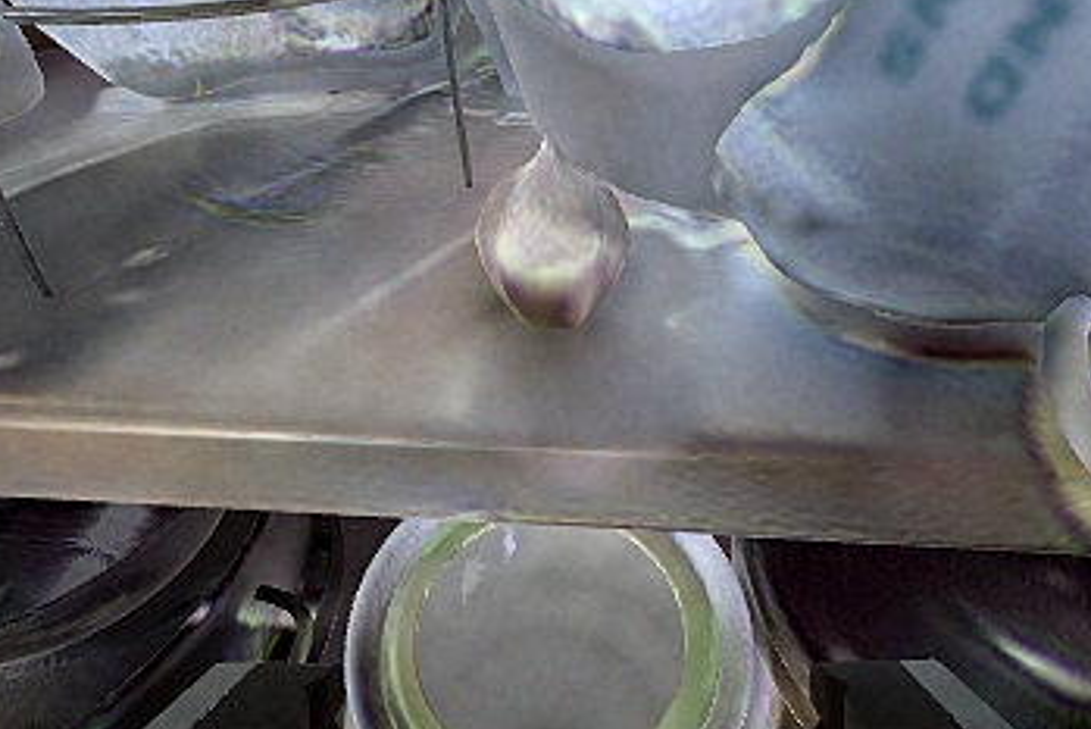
> More than 10 cm wide: is that true of the garlic bulb located at (542, 267)? Reply YES or NO.
NO.
